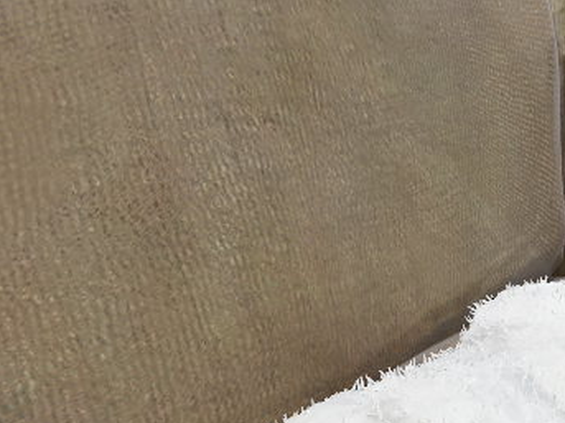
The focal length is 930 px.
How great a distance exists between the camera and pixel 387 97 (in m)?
0.44

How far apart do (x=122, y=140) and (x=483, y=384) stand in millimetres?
165

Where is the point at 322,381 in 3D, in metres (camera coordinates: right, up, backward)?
(0.018, -0.073, -0.409)

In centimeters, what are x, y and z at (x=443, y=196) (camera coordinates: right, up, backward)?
(8.4, 0.7, -48.0)

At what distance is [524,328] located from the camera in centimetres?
26.6

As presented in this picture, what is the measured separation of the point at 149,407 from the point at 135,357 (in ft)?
0.06

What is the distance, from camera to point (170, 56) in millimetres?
345

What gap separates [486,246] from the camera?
1.701ft

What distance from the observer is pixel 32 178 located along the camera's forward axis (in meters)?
0.32

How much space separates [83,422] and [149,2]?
14.7 centimetres

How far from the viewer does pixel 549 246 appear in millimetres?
597

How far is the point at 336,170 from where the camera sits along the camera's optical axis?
0.41m

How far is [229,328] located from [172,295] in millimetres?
29

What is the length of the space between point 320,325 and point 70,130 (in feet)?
0.46

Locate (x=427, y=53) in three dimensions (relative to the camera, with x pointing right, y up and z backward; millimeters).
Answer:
(74, 81, -469)

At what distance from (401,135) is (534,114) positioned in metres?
0.15

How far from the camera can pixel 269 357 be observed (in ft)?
1.25

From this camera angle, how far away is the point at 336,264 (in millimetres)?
413
